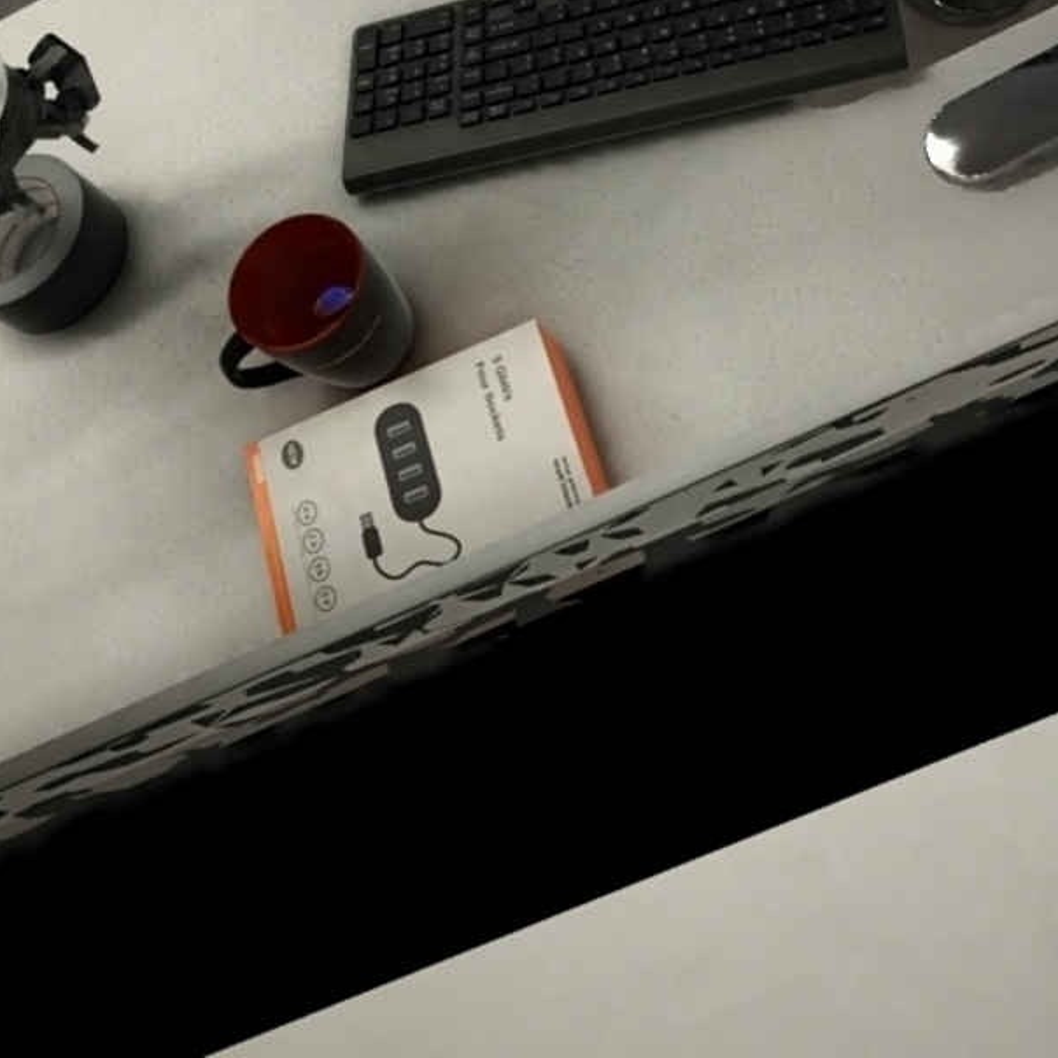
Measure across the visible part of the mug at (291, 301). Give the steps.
Actual size: about 10.4 cm
Opposite edges: (228, 301), (406, 301)
Apparent size = 406 - 228 = 178 px
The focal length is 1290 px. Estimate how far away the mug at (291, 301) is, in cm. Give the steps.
Distance = focal length * actual size / apparent size = 1290 * 10.4 / 178 = 75.4 cm
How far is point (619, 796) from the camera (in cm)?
153.1
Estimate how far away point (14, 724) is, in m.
0.795
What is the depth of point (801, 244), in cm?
75.6
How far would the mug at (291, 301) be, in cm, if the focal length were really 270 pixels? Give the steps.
Distance = focal length * actual size / apparent size = 270 * 10.4 / 178 = 15.8 cm
